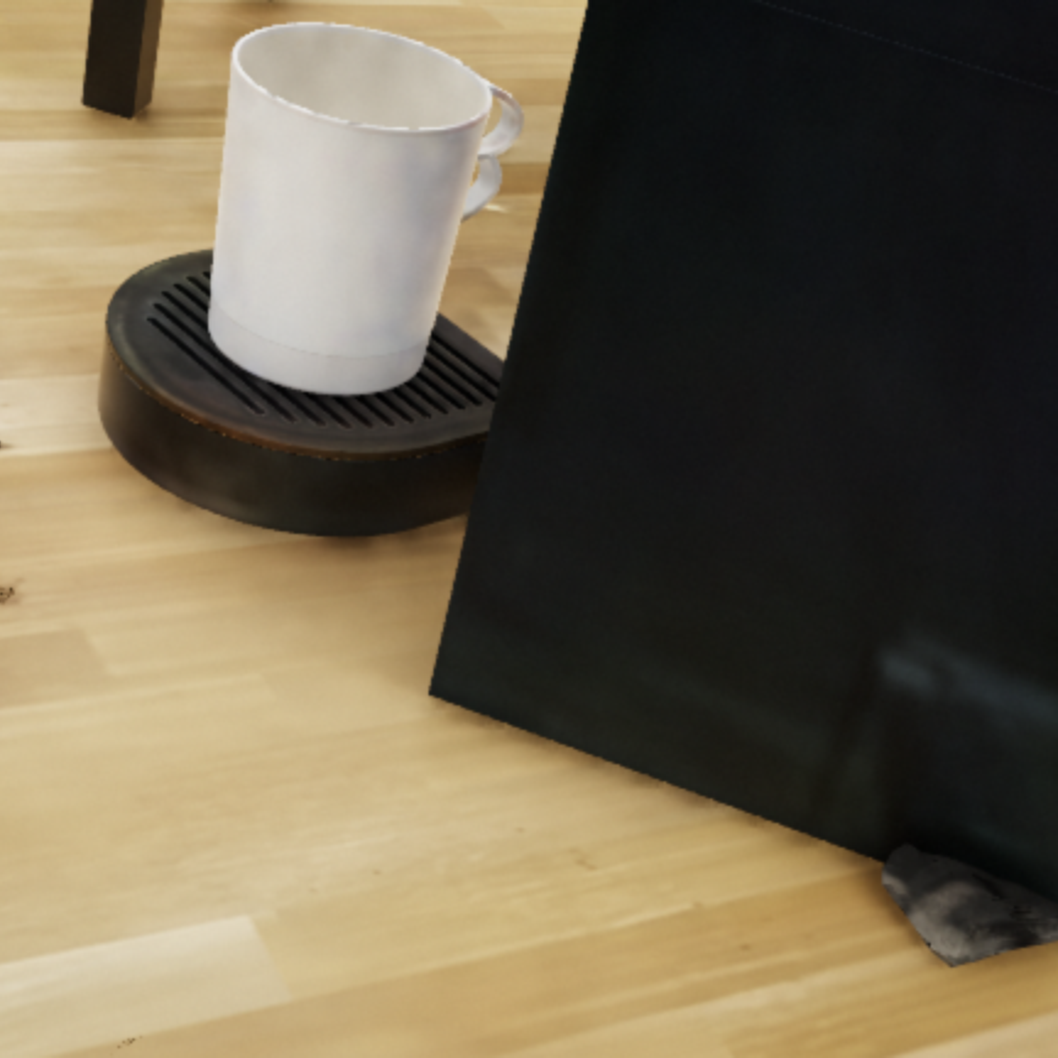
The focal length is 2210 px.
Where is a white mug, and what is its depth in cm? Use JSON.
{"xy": [356, 167], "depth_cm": 57.9}
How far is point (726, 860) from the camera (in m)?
0.53
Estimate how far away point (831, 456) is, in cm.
49.2
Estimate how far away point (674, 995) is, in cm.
49.0
